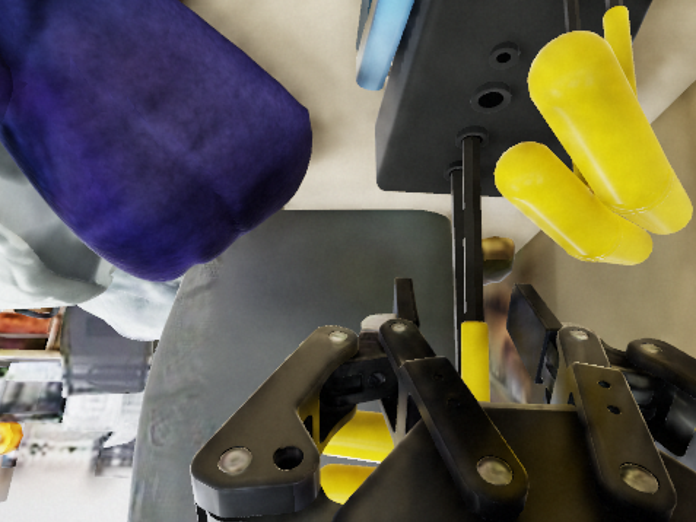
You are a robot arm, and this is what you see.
The range from the camera to the large hex key at <473, 379> is 0.164m.
Pixel <461, 499> sits 0.075m from the camera.
The vector from pixel <172, 162> to the large hex key at <473, 379> has a length of 0.154m.
